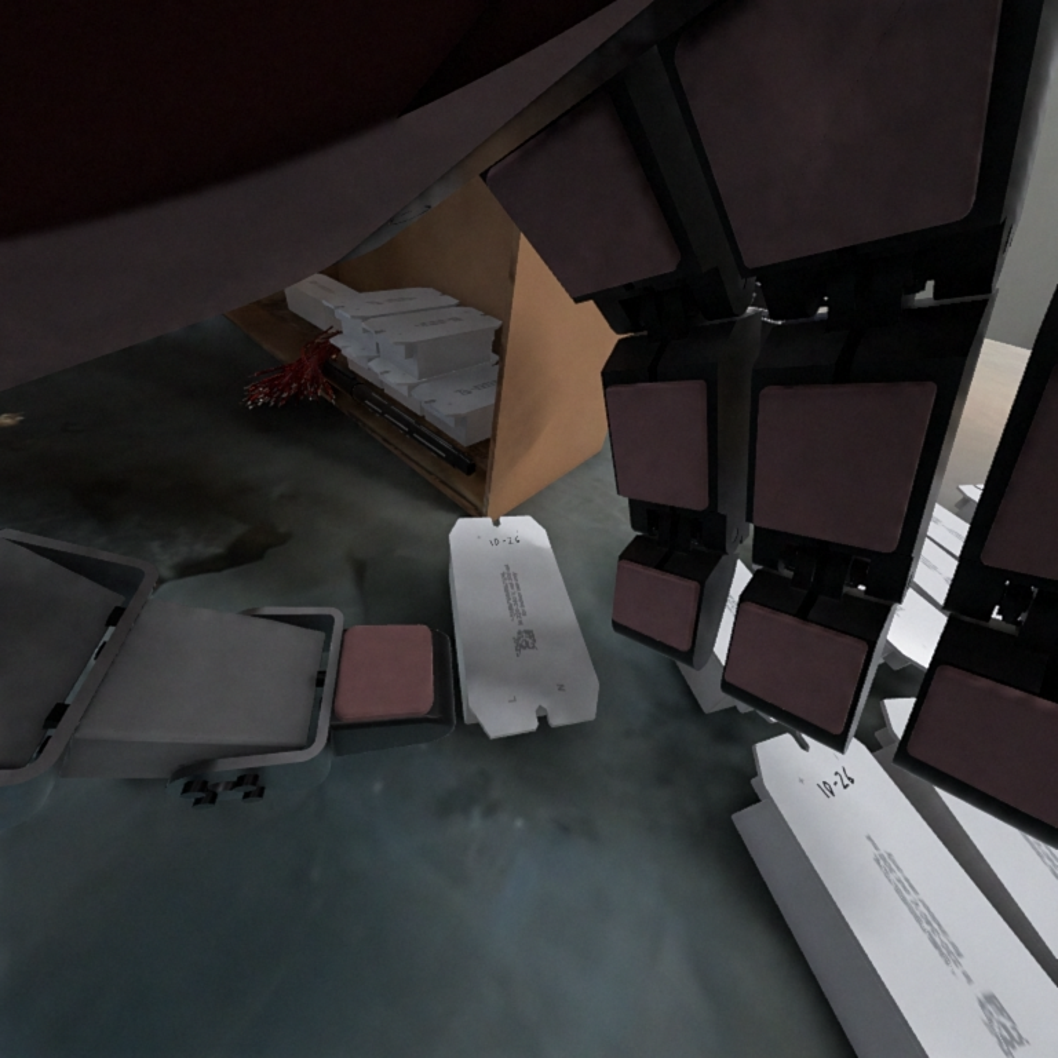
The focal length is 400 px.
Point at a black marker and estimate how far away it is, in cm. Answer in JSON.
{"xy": [415, 426], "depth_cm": 22.4}
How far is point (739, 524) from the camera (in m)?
0.10
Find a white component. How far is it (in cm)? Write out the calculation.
Position in the image: (540, 656)
Edge pixels: (454, 630), (575, 617)
Apparent size = √((575 - 454)² + (630 - 617)²) = 122 px
Real size ≈ 4.1 cm
Distance from the camera = focal length × real size / apparent size = 400 × 4.1 / 122 = 13.4 cm
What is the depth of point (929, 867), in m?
0.10
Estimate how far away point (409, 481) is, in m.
0.21
